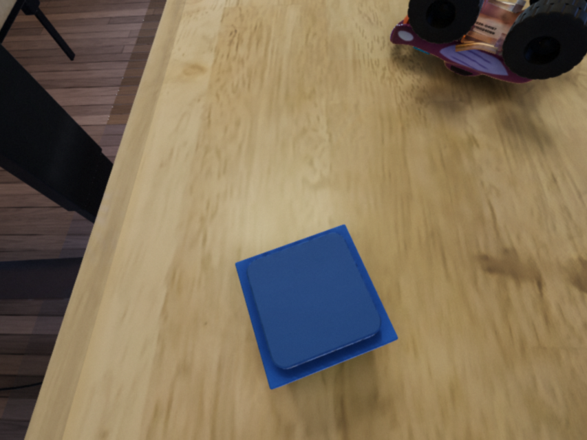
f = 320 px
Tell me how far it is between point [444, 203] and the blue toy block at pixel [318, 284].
8 centimetres
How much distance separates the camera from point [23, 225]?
122 centimetres
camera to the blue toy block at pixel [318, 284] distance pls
8 centimetres
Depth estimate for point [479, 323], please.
11 centimetres
